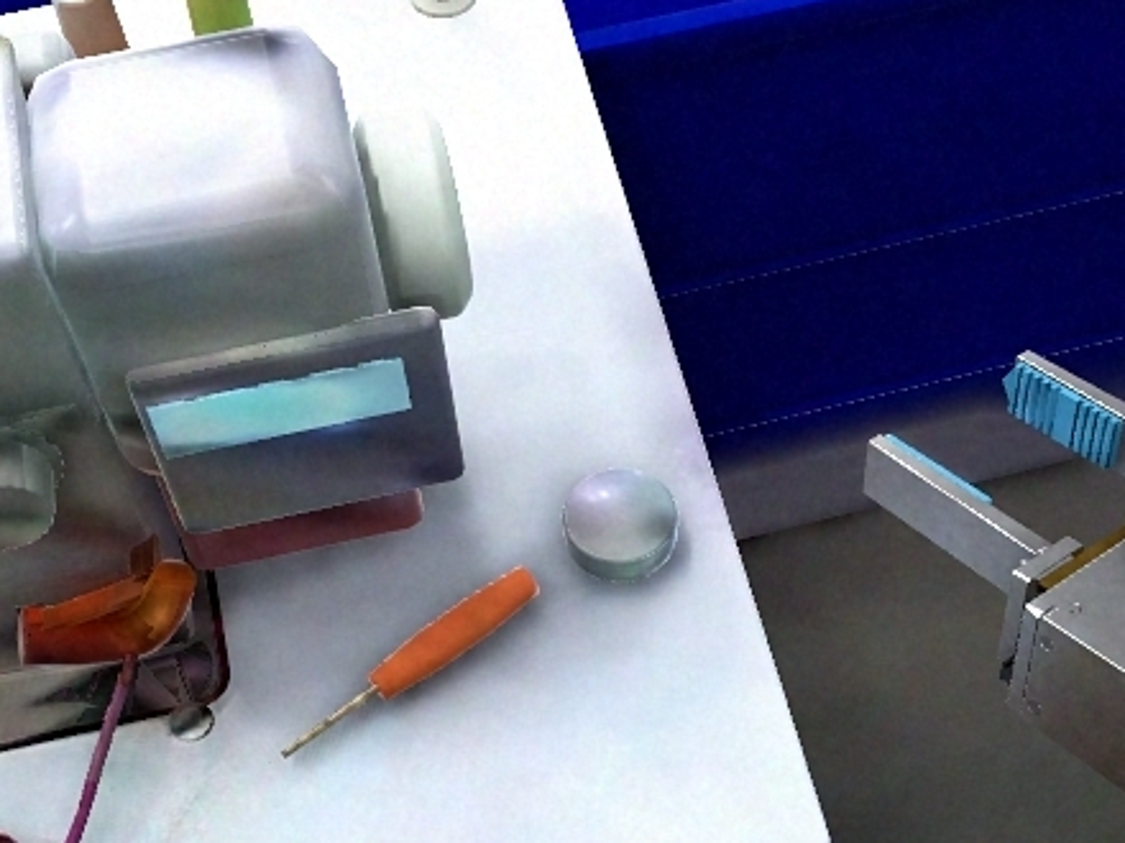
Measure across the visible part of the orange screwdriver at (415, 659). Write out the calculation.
Physical span ≈ 11.8 cm
Opposite edges: (281, 756), (532, 577)
Span in pixels = √((532 - 281)² + (756 - 577)²) = 308 px
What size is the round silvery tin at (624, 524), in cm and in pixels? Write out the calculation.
Physical span ≈ 4.5 cm
Opposite edges: (563, 524), (676, 524)
Span in pixels = 676 - 563 = 113 px
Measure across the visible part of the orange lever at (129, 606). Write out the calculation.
Physical span ≈ 7.0 cm
Opposite edges: (24, 666), (193, 570)
Span in pixels = √((193 - 24)² + (666 - 570)²) = 194 px
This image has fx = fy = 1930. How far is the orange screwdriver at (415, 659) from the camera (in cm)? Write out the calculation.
Distance from the camera = focal length · physical span / span in pixels = 1930 · 11.8 / 308 = 73.9 cm
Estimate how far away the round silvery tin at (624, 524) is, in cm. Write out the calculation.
Distance from the camera = focal length · physical span / span in pixels = 1930 · 4.5 / 113 = 76.9 cm
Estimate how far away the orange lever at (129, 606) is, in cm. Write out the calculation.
Distance from the camera = focal length · physical span / span in pixels = 1930 · 7.0 / 194 = 69.6 cm
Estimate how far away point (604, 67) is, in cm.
110.1
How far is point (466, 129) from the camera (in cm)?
88.9
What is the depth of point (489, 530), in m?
0.777
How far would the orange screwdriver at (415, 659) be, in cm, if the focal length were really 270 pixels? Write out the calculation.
Distance from the camera = focal length · physical span / span in pixels = 270 · 11.8 / 308 = 10.3 cm
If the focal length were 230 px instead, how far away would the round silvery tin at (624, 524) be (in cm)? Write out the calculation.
Distance from the camera = focal length · physical span / span in pixels = 230 · 4.5 / 113 = 9.2 cm
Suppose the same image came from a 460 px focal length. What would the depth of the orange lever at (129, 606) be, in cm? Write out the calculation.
Distance from the camera = focal length · physical span / span in pixels = 460 · 7.0 / 194 = 16.6 cm
